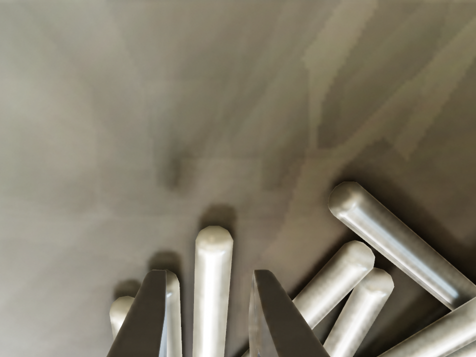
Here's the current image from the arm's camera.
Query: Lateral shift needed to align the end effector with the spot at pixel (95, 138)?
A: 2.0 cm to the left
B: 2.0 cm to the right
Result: A: 2.0 cm to the left
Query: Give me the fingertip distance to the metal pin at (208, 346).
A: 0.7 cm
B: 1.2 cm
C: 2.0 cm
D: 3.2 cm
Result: D: 3.2 cm
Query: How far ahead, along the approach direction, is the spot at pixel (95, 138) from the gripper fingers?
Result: 1.4 cm
